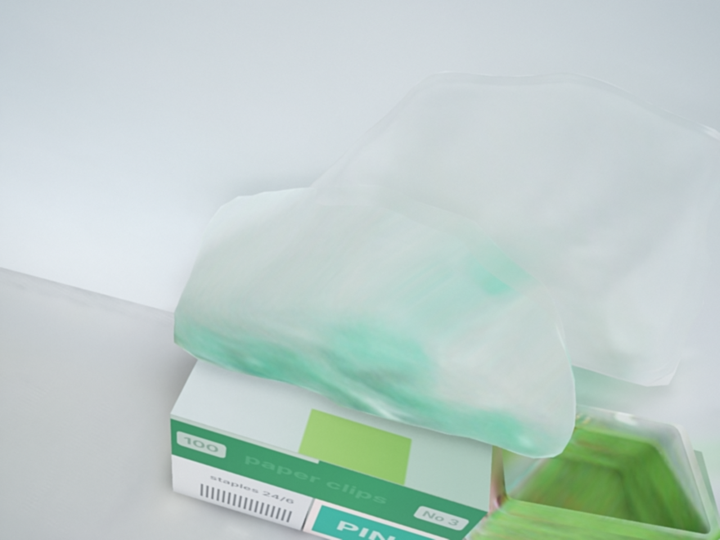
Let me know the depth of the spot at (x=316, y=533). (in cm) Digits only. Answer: 38.9
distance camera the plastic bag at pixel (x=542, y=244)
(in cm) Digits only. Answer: 33.1
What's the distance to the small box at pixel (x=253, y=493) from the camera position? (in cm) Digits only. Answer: 36.5
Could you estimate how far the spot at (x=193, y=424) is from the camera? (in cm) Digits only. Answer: 32.0
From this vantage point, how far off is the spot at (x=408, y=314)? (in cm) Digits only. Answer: 27.8
